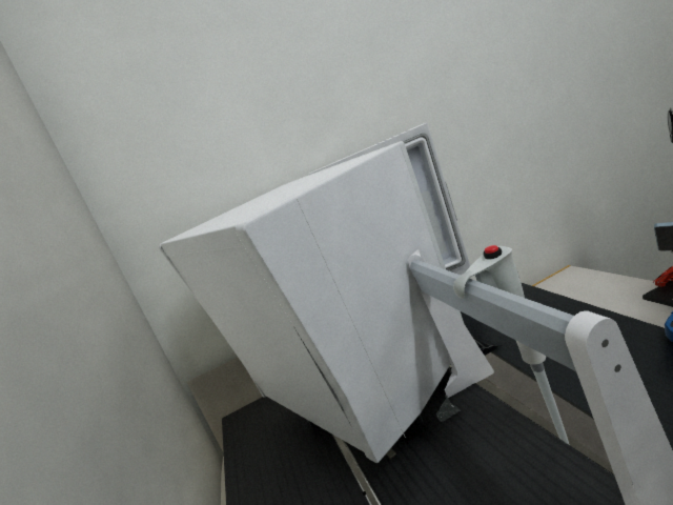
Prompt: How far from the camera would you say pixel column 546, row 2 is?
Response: 0.942 m.

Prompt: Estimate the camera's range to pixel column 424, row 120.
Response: 0.858 m.

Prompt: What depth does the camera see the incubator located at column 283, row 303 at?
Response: 0.353 m.

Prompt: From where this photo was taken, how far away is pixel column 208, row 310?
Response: 0.580 m.

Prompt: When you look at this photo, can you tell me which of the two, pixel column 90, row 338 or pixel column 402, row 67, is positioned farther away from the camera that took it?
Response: Pixel column 402, row 67.

